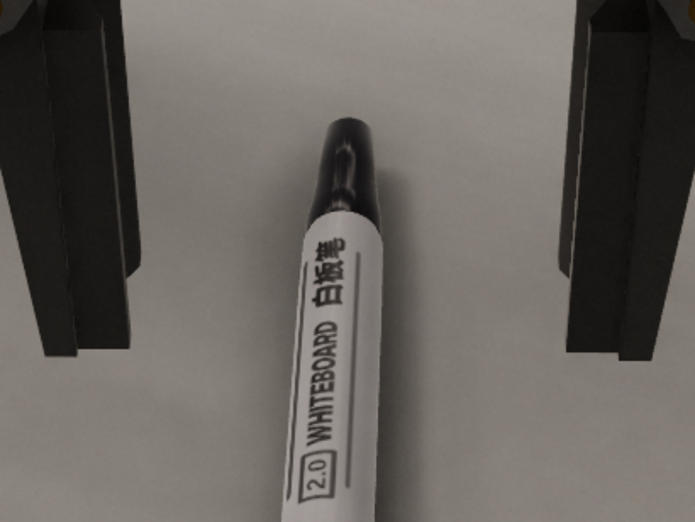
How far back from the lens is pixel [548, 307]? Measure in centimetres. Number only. 43.0
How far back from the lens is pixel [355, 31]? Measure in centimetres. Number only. 49.9
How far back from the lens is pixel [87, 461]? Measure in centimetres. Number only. 39.9
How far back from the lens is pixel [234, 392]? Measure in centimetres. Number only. 41.2
